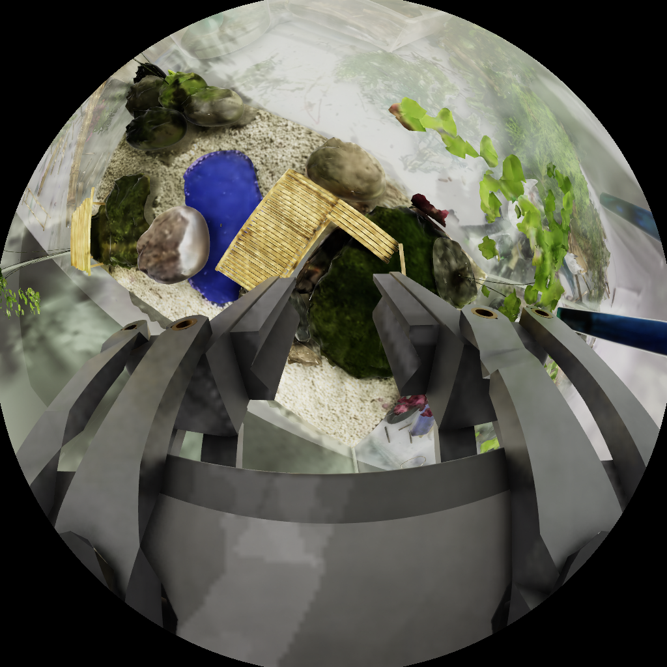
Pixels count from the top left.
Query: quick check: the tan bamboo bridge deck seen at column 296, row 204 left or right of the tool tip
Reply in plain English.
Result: The tan bamboo bridge deck seen at column 296, row 204? left.
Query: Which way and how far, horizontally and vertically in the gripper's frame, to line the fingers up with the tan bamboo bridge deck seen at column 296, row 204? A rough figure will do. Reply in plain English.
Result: It's 1 in to the left and 2 in up.
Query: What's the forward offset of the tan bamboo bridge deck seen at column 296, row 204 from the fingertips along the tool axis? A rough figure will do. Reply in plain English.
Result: Looks like 3 in.
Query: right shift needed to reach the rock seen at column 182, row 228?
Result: nope
